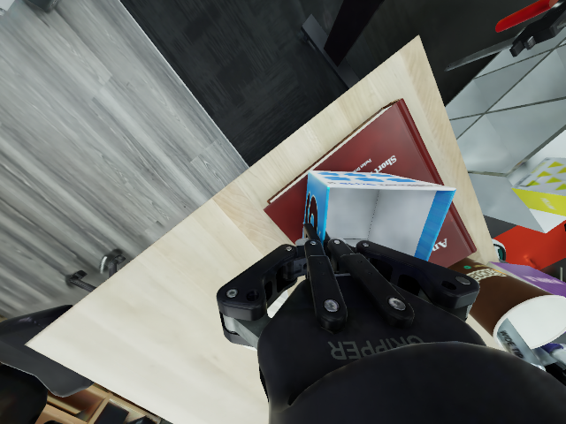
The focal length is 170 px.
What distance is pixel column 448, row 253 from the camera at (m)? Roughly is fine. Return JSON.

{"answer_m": 0.25}

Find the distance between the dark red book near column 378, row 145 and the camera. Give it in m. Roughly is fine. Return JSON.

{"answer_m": 0.20}

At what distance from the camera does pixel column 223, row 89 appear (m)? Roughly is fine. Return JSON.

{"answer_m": 0.95}

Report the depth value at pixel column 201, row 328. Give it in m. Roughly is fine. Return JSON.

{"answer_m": 0.33}

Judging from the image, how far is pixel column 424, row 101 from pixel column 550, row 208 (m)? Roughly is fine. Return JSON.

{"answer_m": 0.67}

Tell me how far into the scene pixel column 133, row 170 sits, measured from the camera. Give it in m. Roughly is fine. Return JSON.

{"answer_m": 1.07}

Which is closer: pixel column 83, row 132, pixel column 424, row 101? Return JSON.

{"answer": "pixel column 424, row 101"}

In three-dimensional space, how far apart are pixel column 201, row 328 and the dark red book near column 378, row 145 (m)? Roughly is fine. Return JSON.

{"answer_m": 0.43}

